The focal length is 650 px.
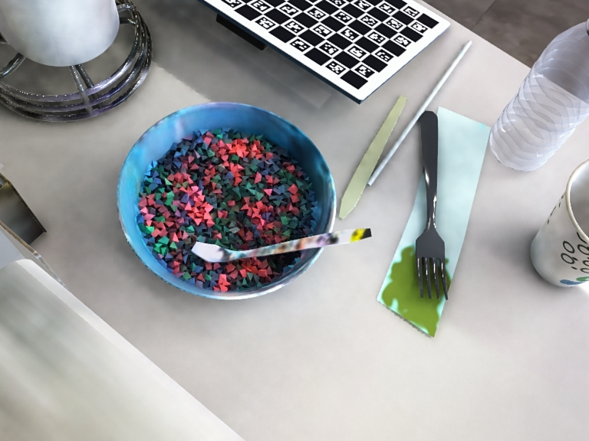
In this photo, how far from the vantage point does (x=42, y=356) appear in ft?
1.11

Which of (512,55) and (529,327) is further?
(512,55)

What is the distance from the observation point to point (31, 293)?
35.1cm

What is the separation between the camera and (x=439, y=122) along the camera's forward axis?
64.7 centimetres

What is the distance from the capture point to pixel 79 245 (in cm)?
57.0

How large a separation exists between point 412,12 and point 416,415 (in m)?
0.41

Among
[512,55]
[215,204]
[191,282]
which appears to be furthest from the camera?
[512,55]

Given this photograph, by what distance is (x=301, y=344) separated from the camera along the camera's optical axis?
549mm

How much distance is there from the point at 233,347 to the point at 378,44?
32.0 centimetres

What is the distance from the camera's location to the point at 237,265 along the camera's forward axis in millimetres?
528

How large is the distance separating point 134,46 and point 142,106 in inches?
2.22

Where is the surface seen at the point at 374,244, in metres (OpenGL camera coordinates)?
(0.073, -0.022, -0.590)

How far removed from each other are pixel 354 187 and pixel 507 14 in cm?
145.6

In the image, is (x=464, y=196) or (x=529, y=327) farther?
(x=464, y=196)

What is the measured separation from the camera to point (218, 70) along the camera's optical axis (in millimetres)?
655

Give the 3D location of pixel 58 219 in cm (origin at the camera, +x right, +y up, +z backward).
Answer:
(-21.0, 0.1, -57.8)

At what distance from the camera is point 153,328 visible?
0.55m
